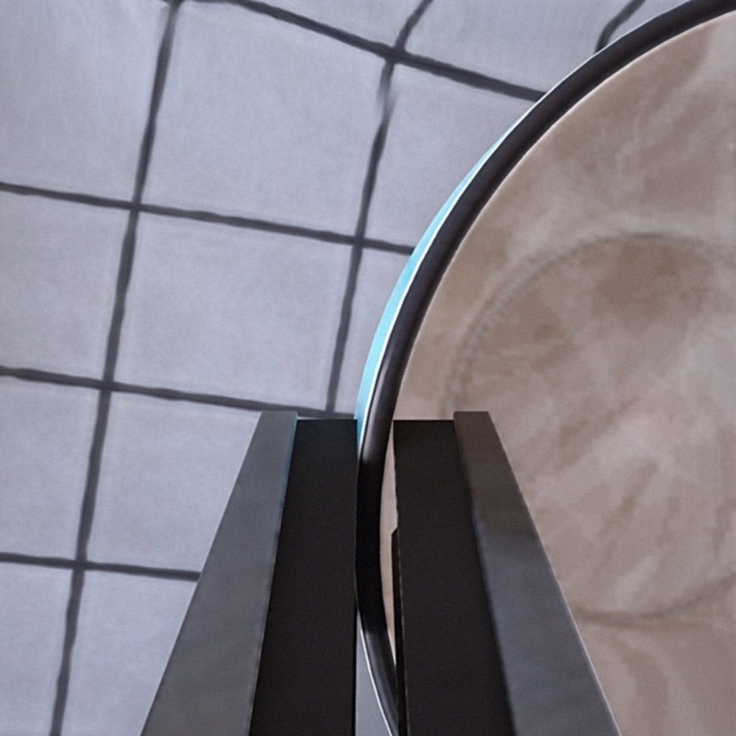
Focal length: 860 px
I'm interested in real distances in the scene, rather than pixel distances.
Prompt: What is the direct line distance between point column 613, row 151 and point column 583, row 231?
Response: Approximately 21 mm

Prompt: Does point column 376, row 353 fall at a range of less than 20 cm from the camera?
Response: Yes

